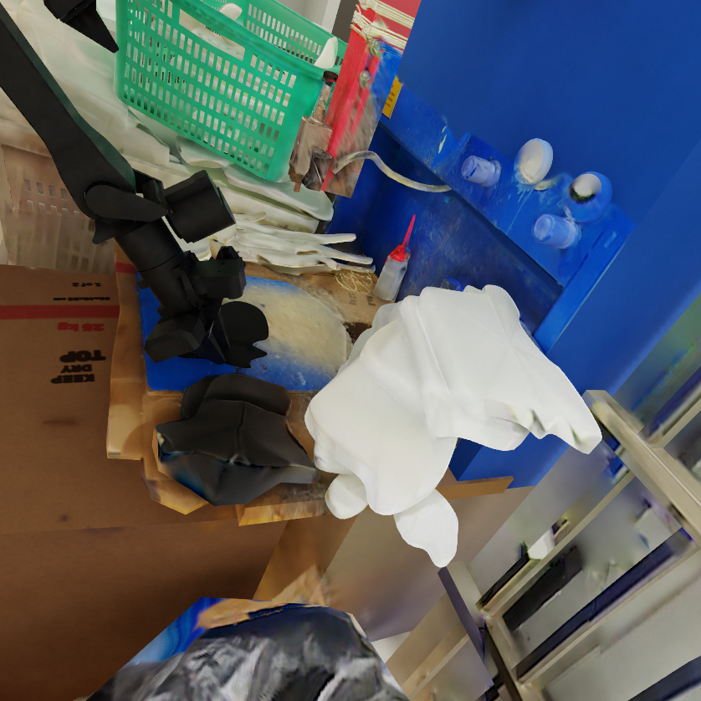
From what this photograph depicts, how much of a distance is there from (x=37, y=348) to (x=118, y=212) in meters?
0.330

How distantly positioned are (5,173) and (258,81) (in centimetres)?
47.2

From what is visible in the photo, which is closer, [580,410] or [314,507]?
[580,410]

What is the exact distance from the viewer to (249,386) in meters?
0.648

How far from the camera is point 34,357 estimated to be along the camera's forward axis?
72.1 cm

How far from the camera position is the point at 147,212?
53.2 cm

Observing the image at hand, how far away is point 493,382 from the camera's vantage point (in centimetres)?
49.5

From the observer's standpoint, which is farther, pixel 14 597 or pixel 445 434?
pixel 14 597

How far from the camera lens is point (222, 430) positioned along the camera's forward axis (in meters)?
0.554

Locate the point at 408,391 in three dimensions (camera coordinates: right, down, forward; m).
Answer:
(0.062, 0.044, 0.515)

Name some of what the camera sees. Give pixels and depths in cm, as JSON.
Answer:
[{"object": "glue bottle", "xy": [395, 265], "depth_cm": 96.9}, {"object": "green plastic basket", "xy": [244, 103], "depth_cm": 89.0}, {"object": "long thin curved strip", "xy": [415, 185], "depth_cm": 72.2}]

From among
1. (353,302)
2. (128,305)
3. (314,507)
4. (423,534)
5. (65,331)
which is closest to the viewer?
(423,534)

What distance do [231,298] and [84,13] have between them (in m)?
0.457

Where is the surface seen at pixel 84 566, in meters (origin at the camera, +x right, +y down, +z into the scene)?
(-0.313, 0.257, 0.603)

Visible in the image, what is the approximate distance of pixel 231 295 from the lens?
0.604 meters

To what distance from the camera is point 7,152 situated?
2.866 feet

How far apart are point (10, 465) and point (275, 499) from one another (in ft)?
1.018

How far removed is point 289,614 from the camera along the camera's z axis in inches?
22.77
